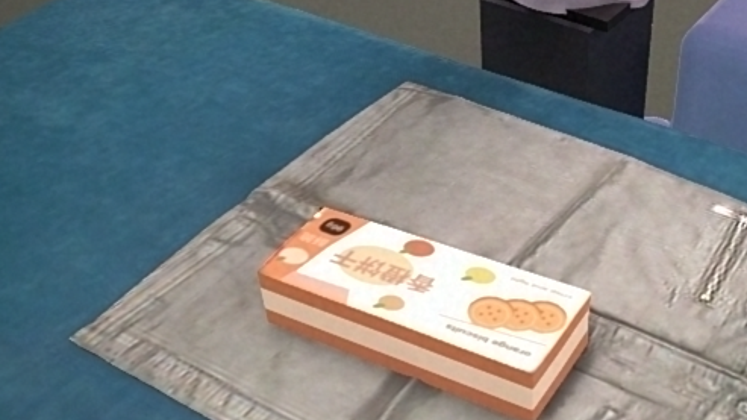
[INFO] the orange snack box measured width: 10.1 centimetres.
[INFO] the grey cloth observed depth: 79.3 centimetres.
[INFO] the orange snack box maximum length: 23.2 centimetres.
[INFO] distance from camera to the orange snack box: 74.6 centimetres.
